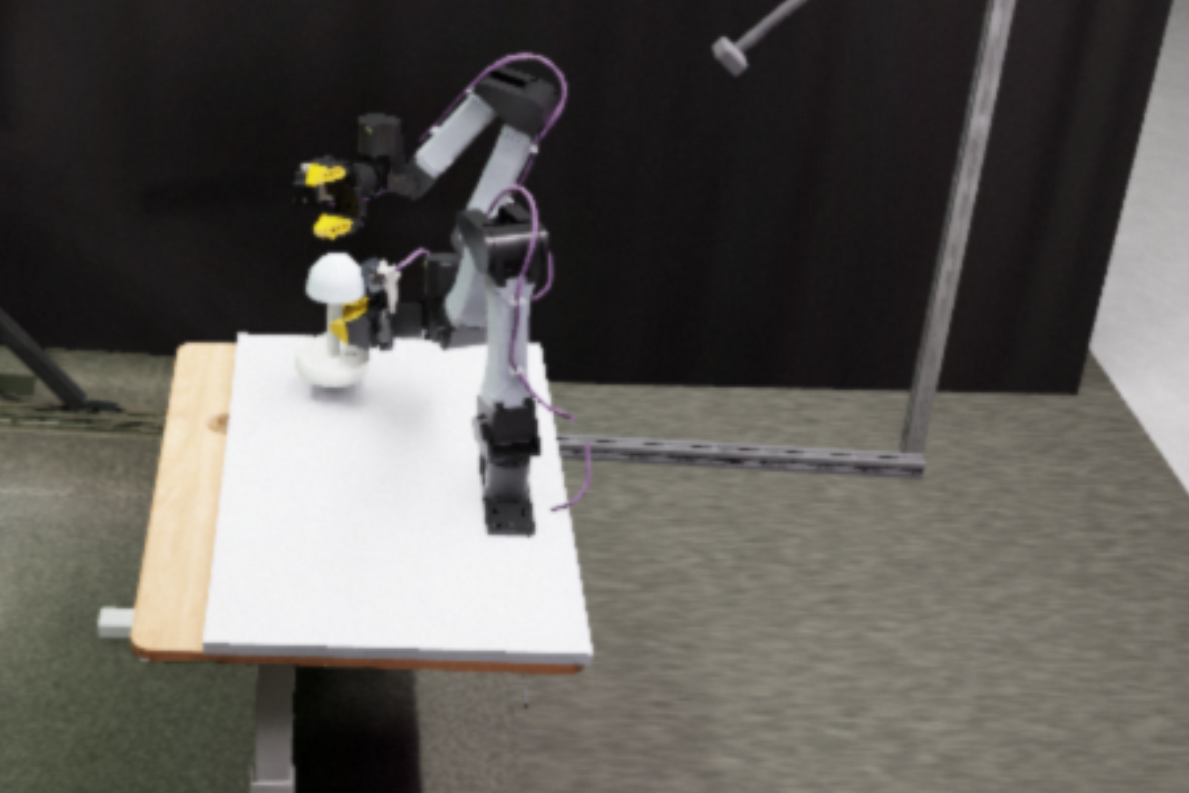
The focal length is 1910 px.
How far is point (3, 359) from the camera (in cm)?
421.3
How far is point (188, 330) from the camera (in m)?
4.219
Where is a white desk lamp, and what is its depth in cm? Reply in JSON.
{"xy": [325, 354], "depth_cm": 298.0}
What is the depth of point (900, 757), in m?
3.185
